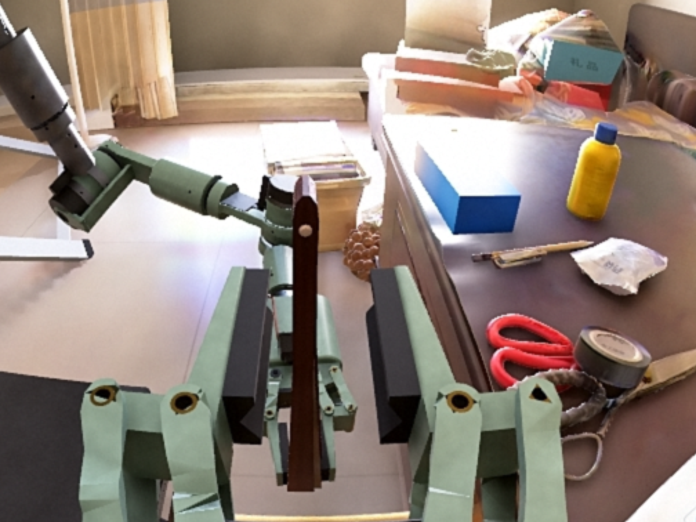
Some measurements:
From the camera's point of view, is the yellow bottle seen at (591, 165) more than 23 cm away?
(A) Yes
(B) No
Answer: A
How much distance lies between the blue box seen at (461, 206) and the small crumpled white packet seen at (622, 268), point to point?
(A) 34.3 cm
(B) 18.8 cm
(C) 62.5 cm
(D) 10.3 cm
Answer: B
Tell me how far into the scene the dark red folding fan seen at (301, 423) sits, measured from the camera.
(A) 48.1 cm
(B) 27.9 cm
Answer: B
does the camera sit more than 80 cm from the small crumpled white packet seen at (622, 268)
(A) No
(B) Yes
Answer: A
I need to know: is the blue box seen at (461, 206) nearer the camera than the large scissors seen at (682, 368) is?
(A) Yes
(B) No
Answer: B
